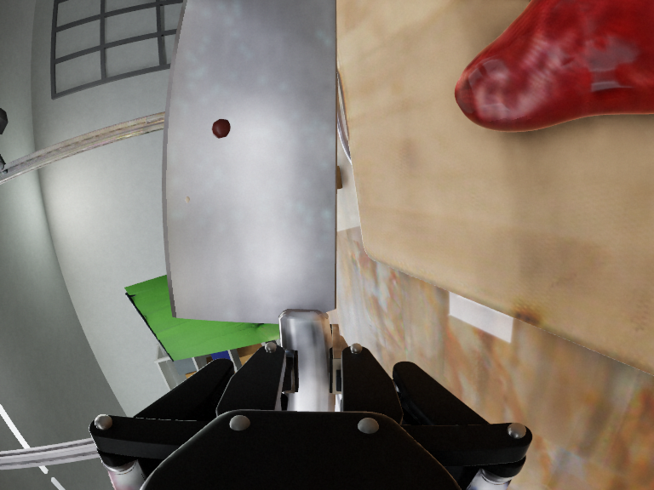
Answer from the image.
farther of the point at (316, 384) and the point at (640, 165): the point at (316, 384)
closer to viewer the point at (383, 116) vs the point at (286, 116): the point at (286, 116)
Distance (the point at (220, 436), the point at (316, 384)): 83 mm
